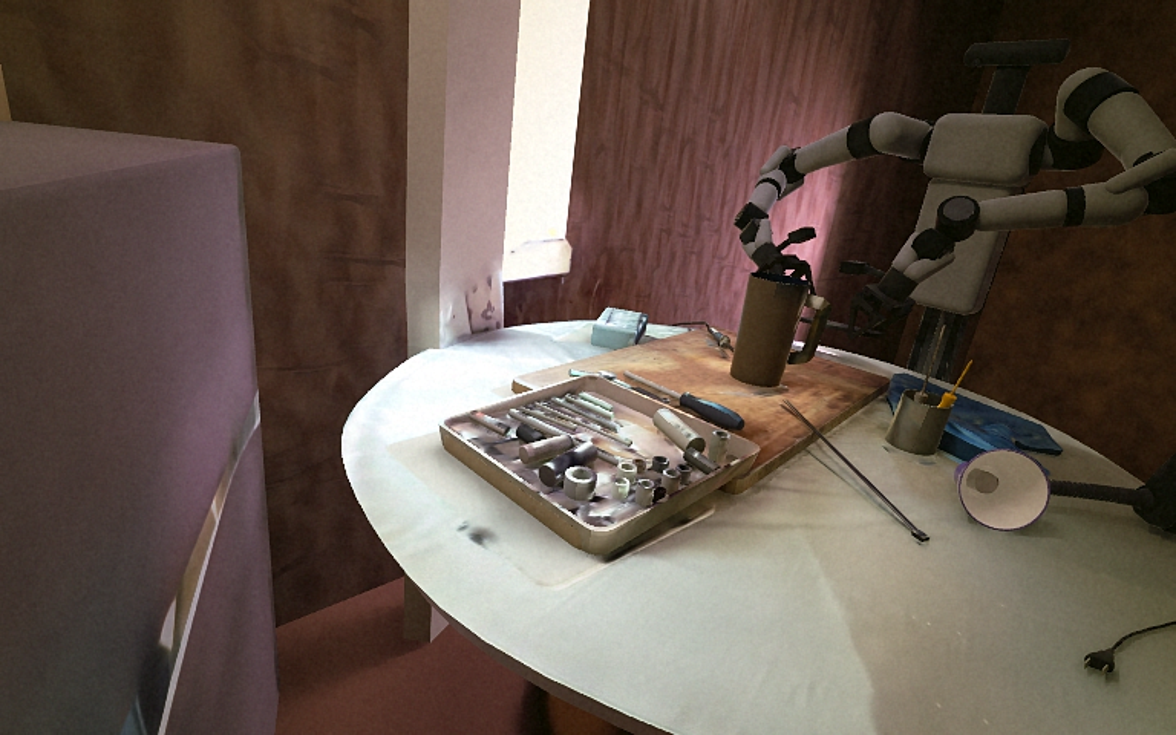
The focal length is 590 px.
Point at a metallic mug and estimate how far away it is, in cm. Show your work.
Location: (775, 314)
Endpoints: (771, 387), (793, 277)
Size in the image = √((793 − 771)² + (387 − 277)²) = 112 px
Actual size ≈ 21.7 cm
Depth = focal length × actual size ÷ size in the image = 590 × 21.7 ÷ 112 = 114.3 cm
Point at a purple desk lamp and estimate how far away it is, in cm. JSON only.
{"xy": [1015, 490], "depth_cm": 80.3}
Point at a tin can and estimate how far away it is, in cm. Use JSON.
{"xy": [910, 427], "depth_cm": 96.7}
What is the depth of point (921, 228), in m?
1.35
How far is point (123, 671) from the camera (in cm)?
40.3
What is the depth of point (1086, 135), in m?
1.11
